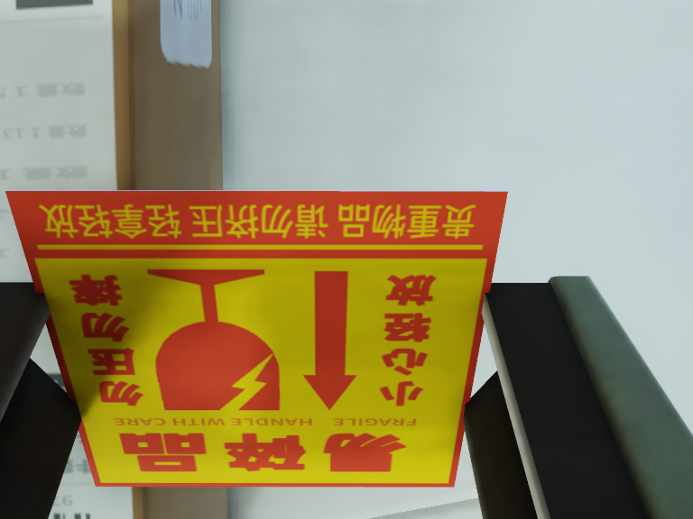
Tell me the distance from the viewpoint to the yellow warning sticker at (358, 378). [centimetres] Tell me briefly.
Its depth is about 9.4 cm.
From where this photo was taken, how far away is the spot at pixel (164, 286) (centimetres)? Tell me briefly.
Looks like 8.5 cm.
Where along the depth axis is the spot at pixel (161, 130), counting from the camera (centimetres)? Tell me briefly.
Approximately 13.8 cm.
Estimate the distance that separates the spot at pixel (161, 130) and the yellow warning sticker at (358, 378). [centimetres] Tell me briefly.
Close to 6.7 cm.
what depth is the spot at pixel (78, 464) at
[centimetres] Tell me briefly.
Roughly 13.2 cm.
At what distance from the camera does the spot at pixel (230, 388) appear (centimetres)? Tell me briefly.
Somewhere near 9.5 cm.
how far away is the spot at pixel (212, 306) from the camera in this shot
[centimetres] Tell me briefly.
The spot at pixel (212, 306) sits about 8.7 cm away.
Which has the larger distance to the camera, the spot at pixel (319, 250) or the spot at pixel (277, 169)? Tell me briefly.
The spot at pixel (277, 169) lies farther out.
